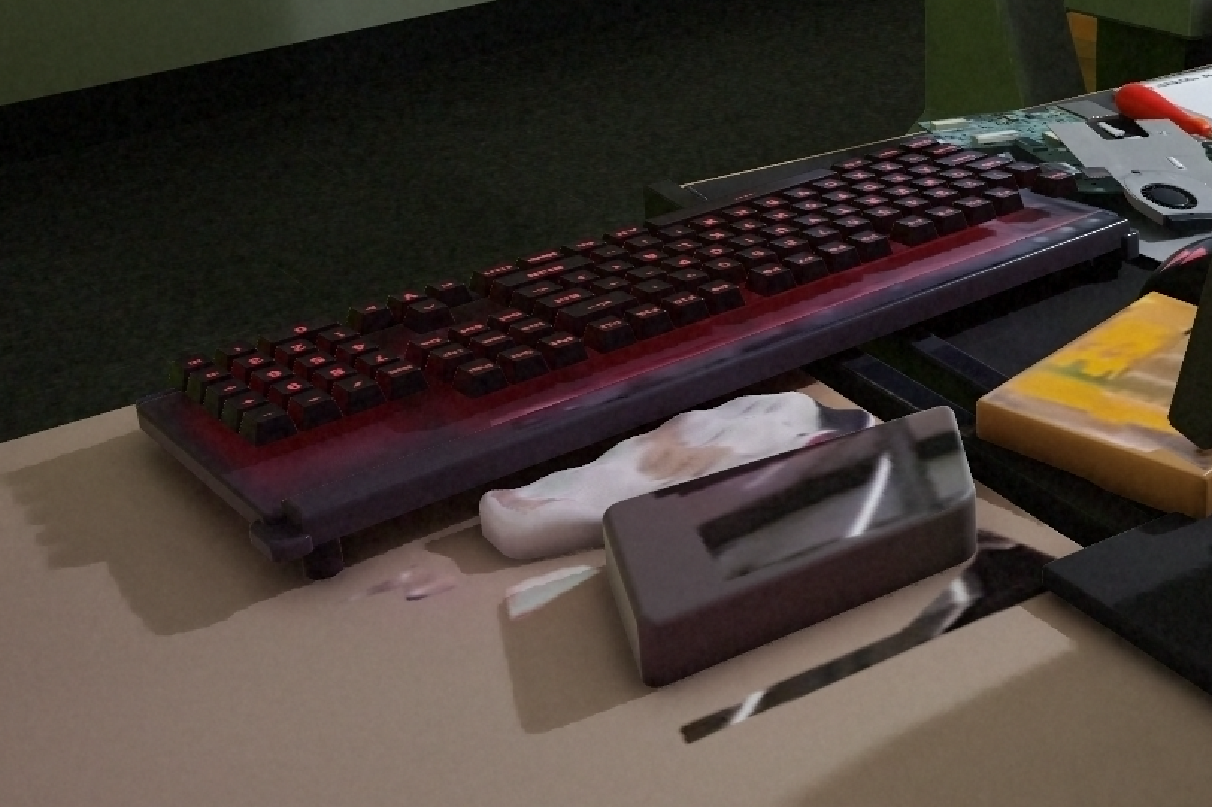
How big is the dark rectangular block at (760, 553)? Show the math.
Actual size ~ 13.9 cm
Edges: (616, 602), (973, 483)
Size in the image = sqrt((973 - 616)**2 + (602 - 483)**2) = 376 px
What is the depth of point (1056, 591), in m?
0.646
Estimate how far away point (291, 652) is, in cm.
64.0
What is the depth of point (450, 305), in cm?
83.7
